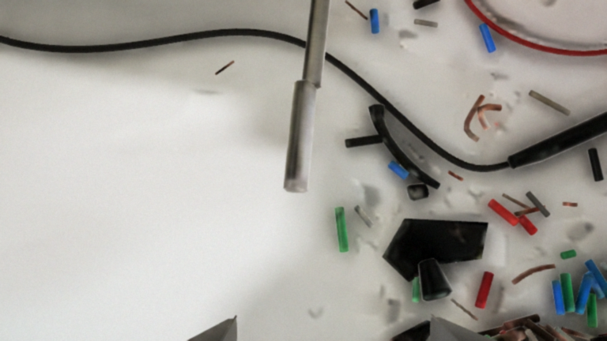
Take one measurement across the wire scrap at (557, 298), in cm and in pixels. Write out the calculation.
True size: about 1.5 cm
Edge pixels: (555, 280), (560, 314)
Apparent size = sqrt((560 - 555)^2 + (314 - 280)^2) = 34 px
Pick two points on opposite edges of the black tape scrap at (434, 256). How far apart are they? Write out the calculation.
True size: about 3.6 cm
Edge pixels: (432, 301), (436, 220)
Apparent size = sqrt((436 - 432)^2 + (301 - 220)^2) = 81 px
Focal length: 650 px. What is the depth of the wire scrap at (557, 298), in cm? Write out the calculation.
Depth = focal length * true size / apparent size = 650 * 1.5 / 34 = 28.7 cm
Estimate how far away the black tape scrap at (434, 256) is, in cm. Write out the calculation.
Depth = focal length * true size / apparent size = 650 * 3.6 / 81 = 28.9 cm
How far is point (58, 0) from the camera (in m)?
0.30
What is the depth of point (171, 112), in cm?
29.1
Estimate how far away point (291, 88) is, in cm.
29.8
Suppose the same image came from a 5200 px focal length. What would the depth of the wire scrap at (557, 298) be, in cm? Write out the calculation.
Depth = focal length * true size / apparent size = 5200 * 1.5 / 34 = 229.4 cm
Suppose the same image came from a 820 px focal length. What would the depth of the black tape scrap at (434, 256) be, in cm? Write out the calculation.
Depth = focal length * true size / apparent size = 820 * 3.6 / 81 = 36.4 cm
